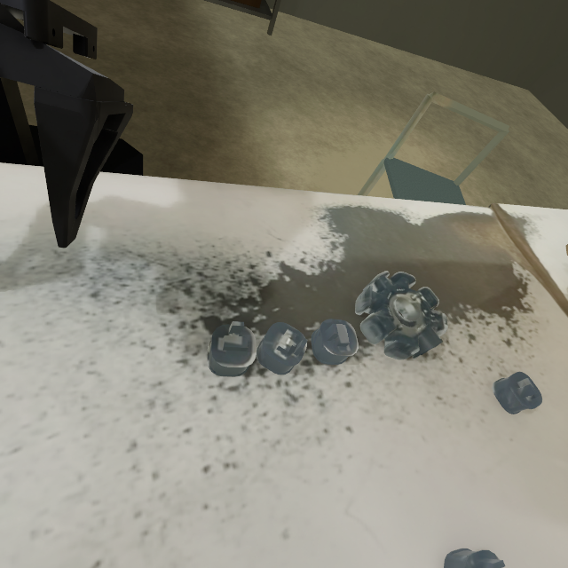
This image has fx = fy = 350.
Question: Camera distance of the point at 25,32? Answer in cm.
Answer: 11.6 cm.

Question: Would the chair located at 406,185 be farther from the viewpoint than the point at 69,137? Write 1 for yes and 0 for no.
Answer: 1

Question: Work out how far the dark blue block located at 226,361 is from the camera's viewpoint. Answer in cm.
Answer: 22.9 cm.

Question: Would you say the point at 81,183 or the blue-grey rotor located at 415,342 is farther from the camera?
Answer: The blue-grey rotor located at 415,342.

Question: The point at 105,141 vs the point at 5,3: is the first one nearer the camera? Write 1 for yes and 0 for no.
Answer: 0

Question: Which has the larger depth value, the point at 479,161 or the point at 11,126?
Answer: The point at 479,161.

